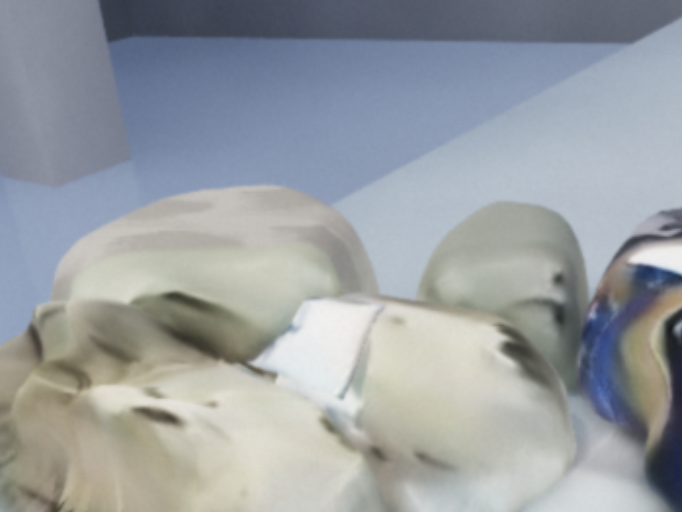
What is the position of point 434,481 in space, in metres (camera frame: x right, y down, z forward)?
(0.061, 0.148, 0.515)

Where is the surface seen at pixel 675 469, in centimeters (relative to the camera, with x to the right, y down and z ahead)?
(20.9, 13.5, 50.4)

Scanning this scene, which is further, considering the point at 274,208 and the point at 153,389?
the point at 274,208

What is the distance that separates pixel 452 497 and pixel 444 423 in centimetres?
5.0

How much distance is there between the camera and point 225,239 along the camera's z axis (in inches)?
26.25

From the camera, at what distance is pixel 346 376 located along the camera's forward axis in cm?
54.3

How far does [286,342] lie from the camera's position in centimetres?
58.2

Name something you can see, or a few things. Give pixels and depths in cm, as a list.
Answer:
- beige fabric bundles [43, 430]: 53.2 cm
- white tag [301, 352]: 56.7 cm

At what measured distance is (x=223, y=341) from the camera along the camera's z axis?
0.597 metres

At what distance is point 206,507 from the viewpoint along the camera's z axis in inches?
17.21

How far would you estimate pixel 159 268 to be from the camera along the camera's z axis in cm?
61.7

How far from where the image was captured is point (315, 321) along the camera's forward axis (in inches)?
23.12

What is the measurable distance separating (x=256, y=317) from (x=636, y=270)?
1.002ft

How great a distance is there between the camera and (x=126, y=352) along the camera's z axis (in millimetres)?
550

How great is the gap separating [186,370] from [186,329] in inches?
1.40

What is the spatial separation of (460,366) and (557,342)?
120mm

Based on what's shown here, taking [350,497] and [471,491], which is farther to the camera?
[471,491]

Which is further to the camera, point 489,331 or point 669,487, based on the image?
point 489,331
